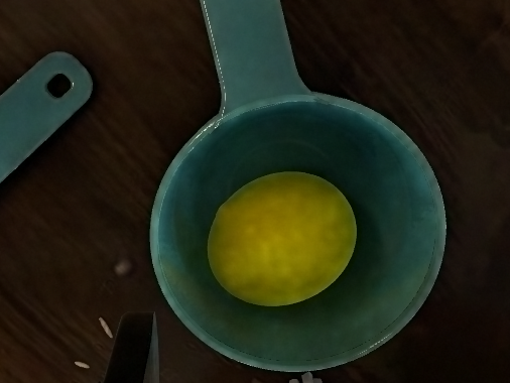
1. With the gripper opened to 40 millimetres, will the yellow toy lemon located at (295,249) fit between the fingers?
A. Yes B. No
B
2. depth of the blue measuring cup located at (27,102)
A. 124 millimetres B. 272 millimetres C. 57 millimetres
B
